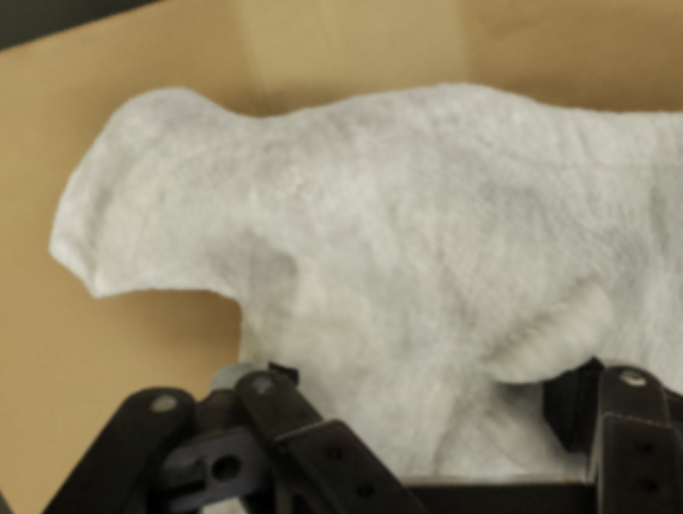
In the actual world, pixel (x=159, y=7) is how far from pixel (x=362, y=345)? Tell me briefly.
~12.7 centimeters
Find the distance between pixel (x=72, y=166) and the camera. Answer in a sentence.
It's roughly 19.9 centimeters from the lens.
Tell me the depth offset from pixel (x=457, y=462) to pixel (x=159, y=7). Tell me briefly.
3.5 centimeters, approximately.
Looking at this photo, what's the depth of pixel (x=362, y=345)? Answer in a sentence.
Its depth is about 12.7 centimeters.
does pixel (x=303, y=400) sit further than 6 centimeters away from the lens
Yes.
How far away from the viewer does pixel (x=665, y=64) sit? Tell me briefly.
Roughly 19.9 centimeters.
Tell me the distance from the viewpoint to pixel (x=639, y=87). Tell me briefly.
Estimated at 20.1 centimeters.
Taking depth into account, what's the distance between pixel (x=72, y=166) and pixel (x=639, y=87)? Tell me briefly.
About 19.3 centimeters apart.
